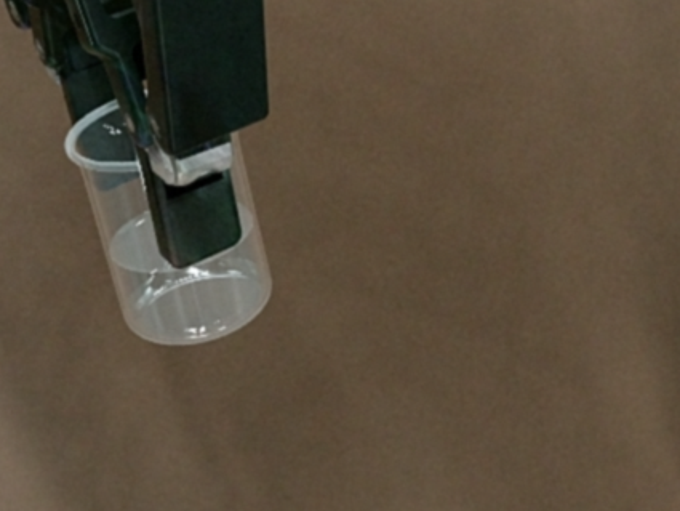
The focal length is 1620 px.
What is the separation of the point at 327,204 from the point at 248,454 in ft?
0.347

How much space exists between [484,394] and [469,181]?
3.50 inches

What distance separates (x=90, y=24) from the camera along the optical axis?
15.28 inches

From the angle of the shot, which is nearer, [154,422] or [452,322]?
[154,422]

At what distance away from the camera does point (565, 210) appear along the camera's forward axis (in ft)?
2.235

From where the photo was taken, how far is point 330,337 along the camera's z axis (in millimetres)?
640

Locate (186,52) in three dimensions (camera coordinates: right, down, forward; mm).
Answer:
(-35, -46, 363)

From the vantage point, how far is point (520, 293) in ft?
2.188

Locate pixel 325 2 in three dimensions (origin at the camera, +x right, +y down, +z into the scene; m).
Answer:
(-0.006, -0.105, 0.673)

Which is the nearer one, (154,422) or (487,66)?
(154,422)

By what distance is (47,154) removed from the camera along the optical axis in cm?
62.6

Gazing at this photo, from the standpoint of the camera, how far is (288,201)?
64.8 cm

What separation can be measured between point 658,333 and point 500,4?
0.512 ft

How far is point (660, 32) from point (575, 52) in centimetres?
4.3

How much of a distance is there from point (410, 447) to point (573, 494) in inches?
2.79

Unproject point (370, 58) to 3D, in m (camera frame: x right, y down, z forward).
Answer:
(0.013, -0.082, 0.673)

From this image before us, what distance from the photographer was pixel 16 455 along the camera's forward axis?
0.597 meters

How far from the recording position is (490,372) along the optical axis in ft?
2.151

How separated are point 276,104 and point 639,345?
0.595ft

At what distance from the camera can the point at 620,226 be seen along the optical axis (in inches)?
27.03
